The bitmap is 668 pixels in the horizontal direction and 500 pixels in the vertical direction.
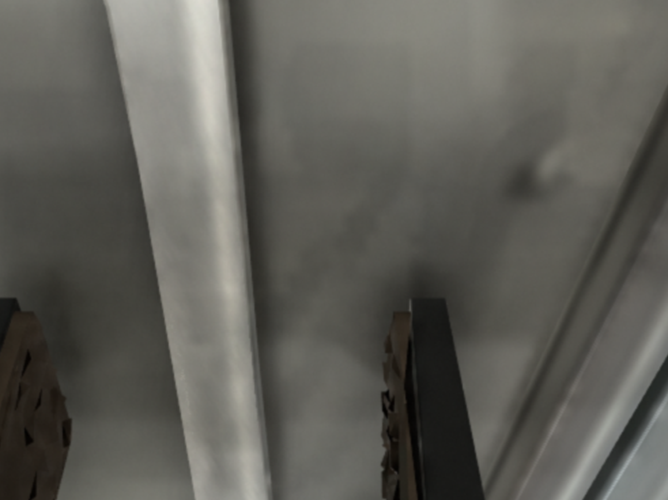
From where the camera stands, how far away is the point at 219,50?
0.305ft

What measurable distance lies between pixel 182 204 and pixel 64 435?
0.124ft

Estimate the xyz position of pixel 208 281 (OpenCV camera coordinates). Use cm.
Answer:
(-1.5, 0.4, 11.3)

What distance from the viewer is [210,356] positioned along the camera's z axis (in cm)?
12.1

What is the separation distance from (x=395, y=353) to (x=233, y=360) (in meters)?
0.025

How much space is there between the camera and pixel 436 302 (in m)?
0.109

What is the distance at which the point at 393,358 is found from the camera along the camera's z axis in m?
0.107

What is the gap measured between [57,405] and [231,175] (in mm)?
39

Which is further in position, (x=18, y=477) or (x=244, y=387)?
(x=244, y=387)

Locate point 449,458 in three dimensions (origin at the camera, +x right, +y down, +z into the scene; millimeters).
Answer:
(12, 21, 93)

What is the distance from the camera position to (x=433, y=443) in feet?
0.311

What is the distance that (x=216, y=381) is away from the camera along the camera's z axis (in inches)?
4.88

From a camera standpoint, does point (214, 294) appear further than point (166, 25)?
Yes

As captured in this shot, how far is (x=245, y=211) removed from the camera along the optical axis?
0.110 metres

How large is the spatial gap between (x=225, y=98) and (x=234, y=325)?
33 millimetres

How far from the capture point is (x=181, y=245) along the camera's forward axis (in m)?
0.109

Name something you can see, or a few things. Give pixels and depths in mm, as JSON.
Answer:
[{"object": "silver open-end wrench", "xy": [207, 243], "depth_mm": 109}]
